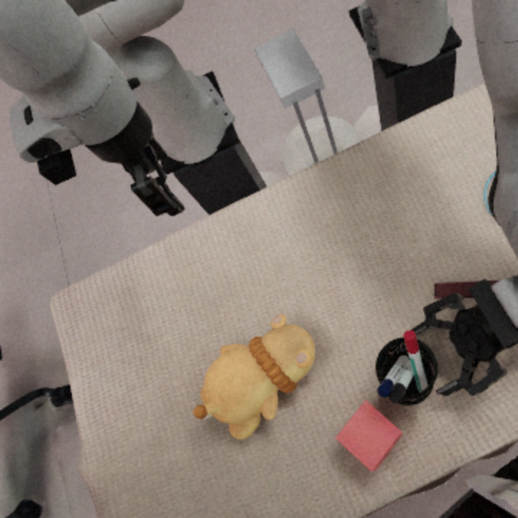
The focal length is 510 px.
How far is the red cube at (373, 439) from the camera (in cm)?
74.0
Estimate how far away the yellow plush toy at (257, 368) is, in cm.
78.2
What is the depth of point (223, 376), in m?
0.78
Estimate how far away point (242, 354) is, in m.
0.80
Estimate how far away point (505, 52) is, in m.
0.49
